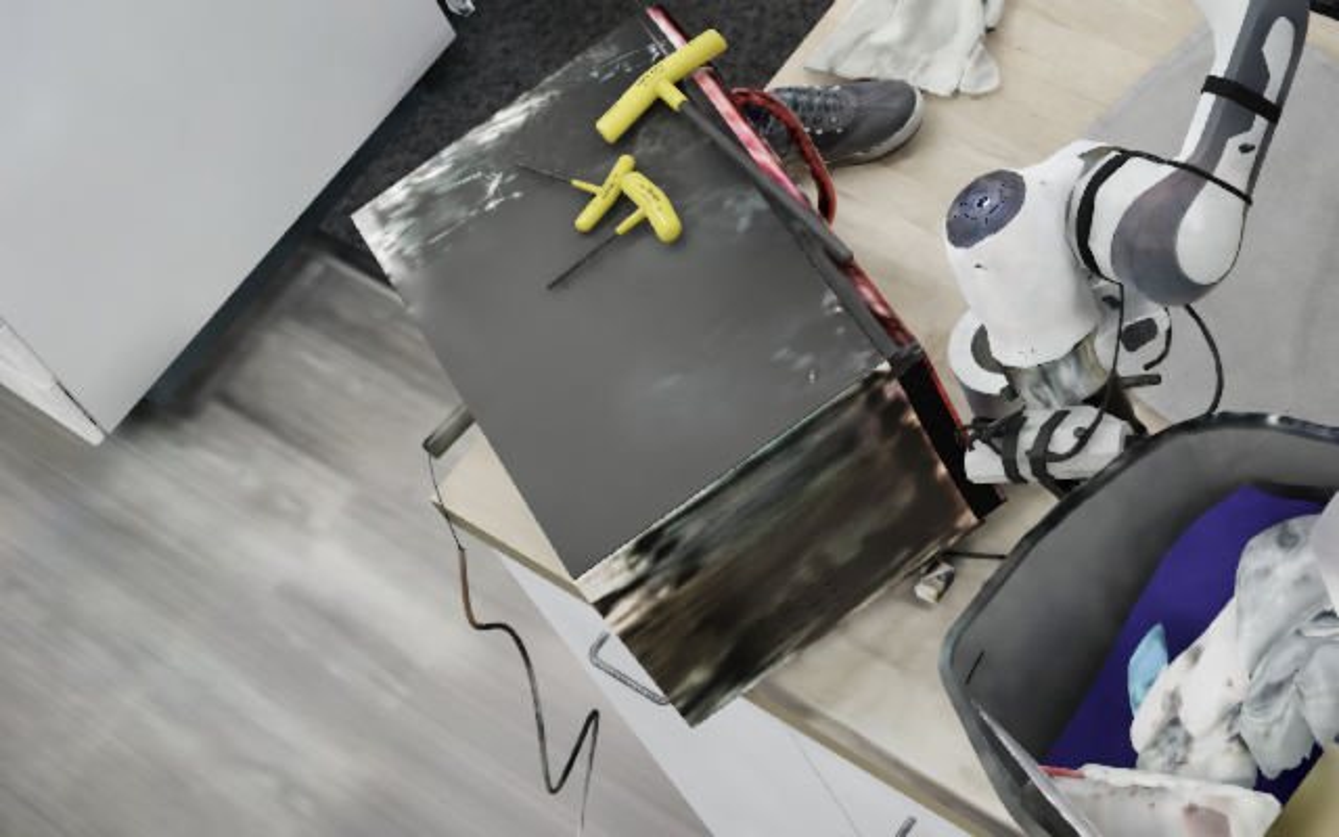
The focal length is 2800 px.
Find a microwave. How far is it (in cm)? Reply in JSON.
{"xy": [712, 444], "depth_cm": 218.0}
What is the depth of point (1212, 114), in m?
2.050
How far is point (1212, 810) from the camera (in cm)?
192.1
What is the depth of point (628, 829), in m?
3.362
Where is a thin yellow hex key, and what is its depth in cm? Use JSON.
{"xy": [591, 212], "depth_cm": 233.6}
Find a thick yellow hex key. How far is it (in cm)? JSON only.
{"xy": [664, 220], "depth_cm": 229.3}
